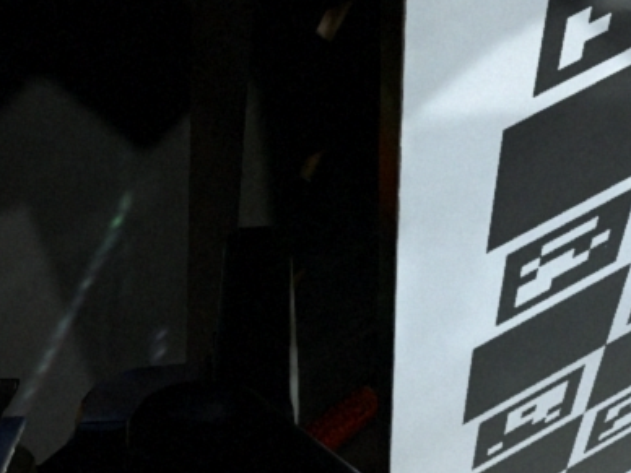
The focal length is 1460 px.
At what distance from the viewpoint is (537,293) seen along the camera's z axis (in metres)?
0.148

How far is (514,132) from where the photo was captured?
117mm

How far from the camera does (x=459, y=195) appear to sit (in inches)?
4.77

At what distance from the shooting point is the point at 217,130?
164 mm

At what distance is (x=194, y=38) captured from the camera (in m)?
0.156

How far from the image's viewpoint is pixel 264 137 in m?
0.163

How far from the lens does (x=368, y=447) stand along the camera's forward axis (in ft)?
0.818

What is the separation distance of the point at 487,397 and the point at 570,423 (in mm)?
29

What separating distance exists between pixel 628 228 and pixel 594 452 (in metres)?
0.069

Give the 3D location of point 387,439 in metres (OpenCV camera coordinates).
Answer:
(0.008, 0.022, 0.161)

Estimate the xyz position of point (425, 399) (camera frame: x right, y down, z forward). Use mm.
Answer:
(12, 17, 155)

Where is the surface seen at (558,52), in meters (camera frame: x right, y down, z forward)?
(0.018, -0.014, 0.111)

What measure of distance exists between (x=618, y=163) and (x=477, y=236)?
15 mm

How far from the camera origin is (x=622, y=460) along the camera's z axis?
0.220 meters

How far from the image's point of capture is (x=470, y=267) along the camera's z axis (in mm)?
134

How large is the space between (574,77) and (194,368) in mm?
43
